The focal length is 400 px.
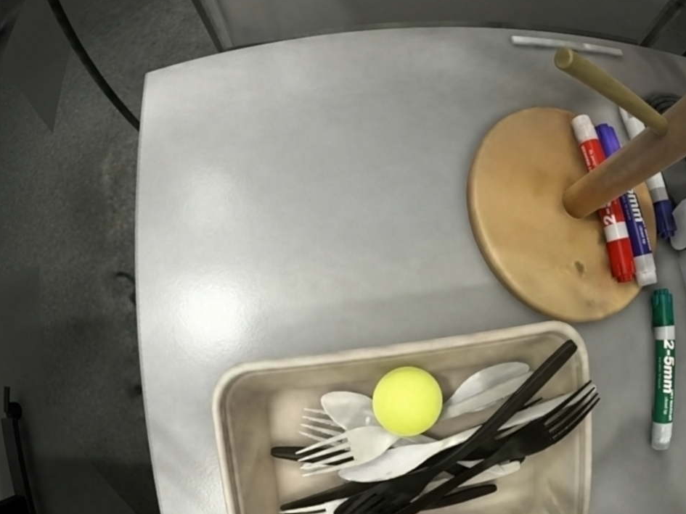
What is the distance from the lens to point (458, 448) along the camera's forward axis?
0.651ft

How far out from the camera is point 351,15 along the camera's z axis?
925 millimetres

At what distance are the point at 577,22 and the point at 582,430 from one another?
1.23 metres

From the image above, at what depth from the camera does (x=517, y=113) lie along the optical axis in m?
0.27

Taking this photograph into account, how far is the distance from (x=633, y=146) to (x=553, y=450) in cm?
18.7

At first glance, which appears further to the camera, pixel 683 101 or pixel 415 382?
pixel 415 382

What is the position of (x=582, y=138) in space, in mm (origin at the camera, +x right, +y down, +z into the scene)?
(177, -90, 253)

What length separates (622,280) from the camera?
0.23 meters

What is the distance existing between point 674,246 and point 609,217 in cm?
8.8

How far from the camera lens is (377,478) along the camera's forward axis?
0.685 feet

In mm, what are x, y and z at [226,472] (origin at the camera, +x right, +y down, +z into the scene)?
(-63, 119, 193)

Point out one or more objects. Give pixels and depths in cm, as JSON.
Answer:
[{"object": "black plastic fork", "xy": [402, 492], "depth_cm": 21.3}, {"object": "white plastic fork", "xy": [332, 507], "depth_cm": 22.1}, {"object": "yellow ball", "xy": [414, 394], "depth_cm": 20.0}, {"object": "black plastic utensil", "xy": [483, 488], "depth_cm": 22.5}]

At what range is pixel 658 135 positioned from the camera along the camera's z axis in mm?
147

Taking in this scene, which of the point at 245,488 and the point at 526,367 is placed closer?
the point at 245,488

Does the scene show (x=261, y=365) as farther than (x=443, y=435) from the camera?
No

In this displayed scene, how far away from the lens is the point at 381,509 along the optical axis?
222 millimetres

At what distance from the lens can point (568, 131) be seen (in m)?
0.27

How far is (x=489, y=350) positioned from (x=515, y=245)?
76mm
